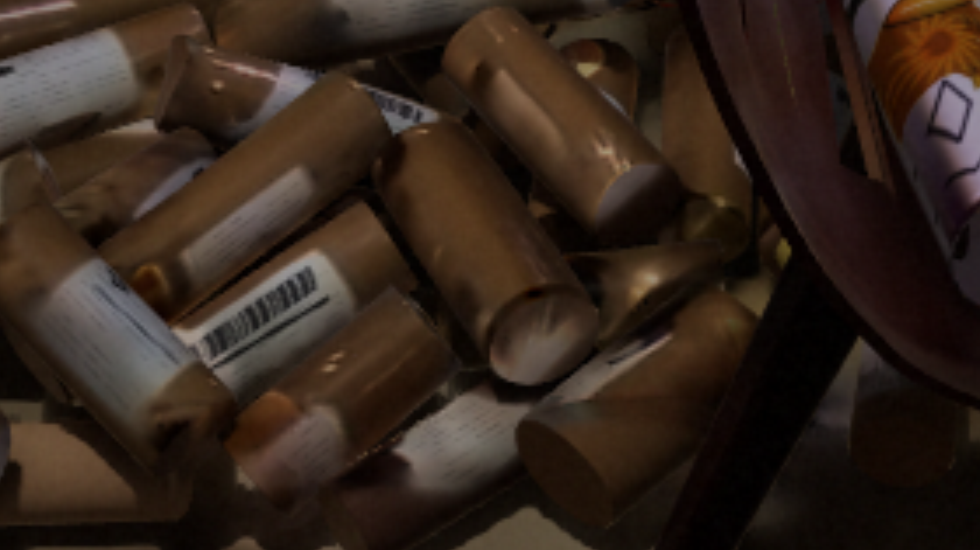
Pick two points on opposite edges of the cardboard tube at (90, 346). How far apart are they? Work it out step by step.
Actual span ≈ 4.9 cm
Edges: (59, 377), (139, 300)
Span in the image = √((139 - 59)² + (377 - 300)²) = 111 px
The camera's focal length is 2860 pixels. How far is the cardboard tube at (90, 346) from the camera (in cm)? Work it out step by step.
Distance = focal length × actual span / span in the image = 2860 × 4.9 / 111 = 126.3 cm
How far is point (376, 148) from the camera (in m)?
1.44
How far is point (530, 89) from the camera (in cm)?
145.5
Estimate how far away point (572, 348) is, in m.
1.35
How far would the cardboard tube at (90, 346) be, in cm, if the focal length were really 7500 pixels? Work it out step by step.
Distance = focal length × actual span / span in the image = 7500 × 4.9 / 111 = 331.1 cm
